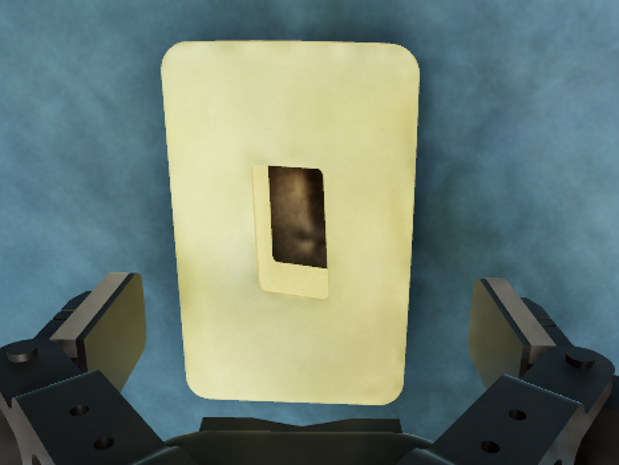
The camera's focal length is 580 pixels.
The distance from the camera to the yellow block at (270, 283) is 17.9 centimetres.
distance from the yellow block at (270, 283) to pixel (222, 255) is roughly 1.8 centimetres
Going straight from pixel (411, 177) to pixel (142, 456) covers 10.9 centimetres.
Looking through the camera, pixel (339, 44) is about 15.1 centimetres away.
